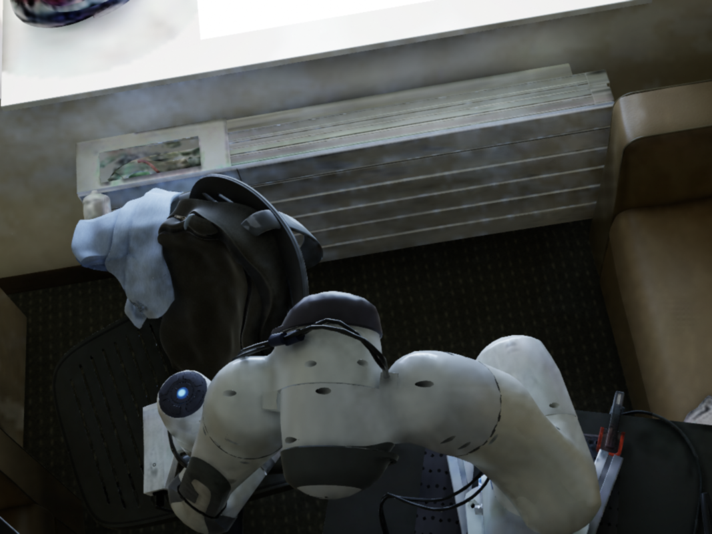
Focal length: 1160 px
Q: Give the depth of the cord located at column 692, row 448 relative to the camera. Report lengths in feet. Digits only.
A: 6.0
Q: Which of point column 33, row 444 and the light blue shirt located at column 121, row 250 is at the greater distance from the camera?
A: point column 33, row 444
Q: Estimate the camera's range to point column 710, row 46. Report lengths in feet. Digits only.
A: 7.8
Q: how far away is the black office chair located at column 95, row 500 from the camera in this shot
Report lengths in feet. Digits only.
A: 7.1
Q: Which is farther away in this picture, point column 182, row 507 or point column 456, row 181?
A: point column 456, row 181
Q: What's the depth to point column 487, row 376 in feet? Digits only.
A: 4.1
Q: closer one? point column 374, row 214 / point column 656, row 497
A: point column 656, row 497
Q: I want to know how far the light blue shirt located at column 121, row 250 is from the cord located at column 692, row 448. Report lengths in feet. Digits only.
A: 3.4
